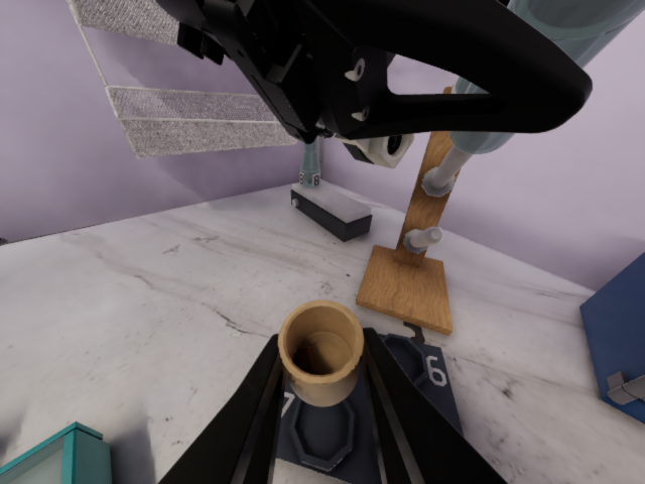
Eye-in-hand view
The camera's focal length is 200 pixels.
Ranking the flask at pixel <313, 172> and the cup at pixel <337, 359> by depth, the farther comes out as the flask.
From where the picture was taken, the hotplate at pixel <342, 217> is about 0.359 metres away.
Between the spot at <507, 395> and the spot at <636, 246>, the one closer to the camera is the spot at <507, 395>.
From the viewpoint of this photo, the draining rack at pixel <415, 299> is 0.254 metres away.
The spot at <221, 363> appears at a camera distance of 0.198 metres.
